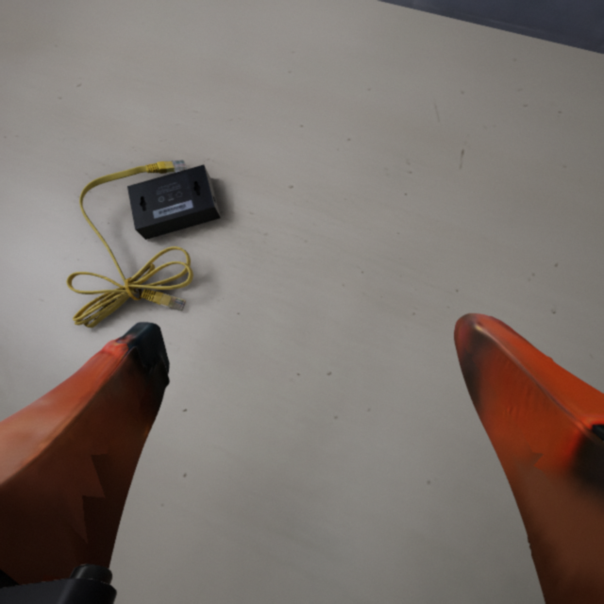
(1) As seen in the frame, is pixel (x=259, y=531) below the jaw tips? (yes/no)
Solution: Yes
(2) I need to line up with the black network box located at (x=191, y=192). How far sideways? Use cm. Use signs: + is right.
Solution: -11.7
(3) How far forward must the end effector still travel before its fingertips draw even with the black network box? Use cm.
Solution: 27.4
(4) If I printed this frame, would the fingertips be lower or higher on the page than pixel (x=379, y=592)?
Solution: Higher
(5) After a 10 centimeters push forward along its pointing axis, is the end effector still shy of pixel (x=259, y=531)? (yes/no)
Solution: No
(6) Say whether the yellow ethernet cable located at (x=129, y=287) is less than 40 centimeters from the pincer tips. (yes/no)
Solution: Yes
